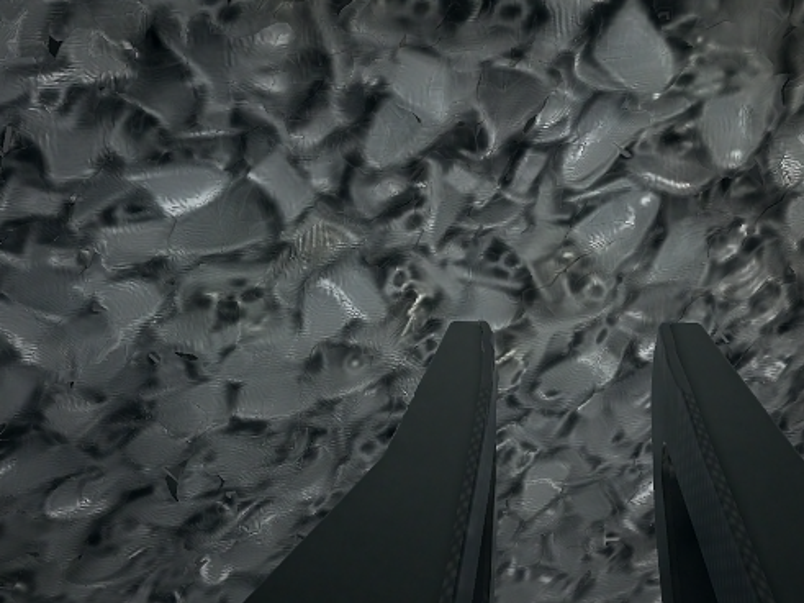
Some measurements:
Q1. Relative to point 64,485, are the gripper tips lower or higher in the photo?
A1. higher

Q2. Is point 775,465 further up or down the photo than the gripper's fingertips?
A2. down

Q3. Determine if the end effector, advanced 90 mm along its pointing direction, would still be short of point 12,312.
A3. yes

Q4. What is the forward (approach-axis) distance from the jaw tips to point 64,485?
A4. 198 mm

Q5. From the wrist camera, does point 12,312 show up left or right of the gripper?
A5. left

